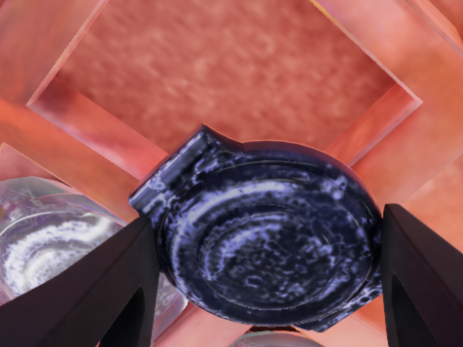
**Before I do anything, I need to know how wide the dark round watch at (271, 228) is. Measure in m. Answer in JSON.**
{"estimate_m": 0.051}

